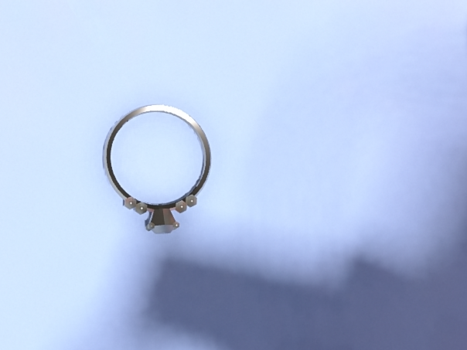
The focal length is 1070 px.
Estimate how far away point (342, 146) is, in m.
0.20
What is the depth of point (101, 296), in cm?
19.4
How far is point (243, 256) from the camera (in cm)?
19.8
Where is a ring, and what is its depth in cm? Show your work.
Location: (162, 215)
Opposite edges: (119, 119), (197, 203)
Apparent span = √((197 − 119)² + (203 − 119)²) = 115 px
True span ≈ 2.1 cm
Depth = focal length × true span ÷ apparent span = 1070 × 2.1 ÷ 115 = 19.5 cm
